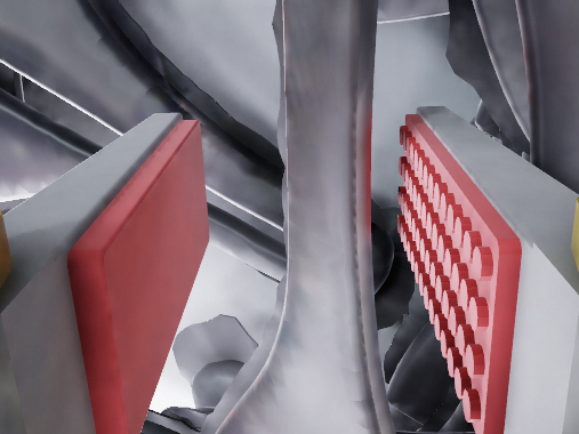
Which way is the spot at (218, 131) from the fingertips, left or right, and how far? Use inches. 1.0 inches to the left
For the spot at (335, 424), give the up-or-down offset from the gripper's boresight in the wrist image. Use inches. 2.1 inches down
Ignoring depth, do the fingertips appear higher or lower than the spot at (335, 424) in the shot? higher
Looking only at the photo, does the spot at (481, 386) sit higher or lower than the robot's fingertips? lower
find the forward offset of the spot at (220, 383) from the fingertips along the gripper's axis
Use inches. 4.1 inches
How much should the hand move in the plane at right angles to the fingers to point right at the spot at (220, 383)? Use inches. 1.2 inches to the left / 4.3 inches down
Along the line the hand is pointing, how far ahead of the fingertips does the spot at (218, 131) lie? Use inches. 3.5 inches
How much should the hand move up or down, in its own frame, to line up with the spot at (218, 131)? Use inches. 0.4 inches down
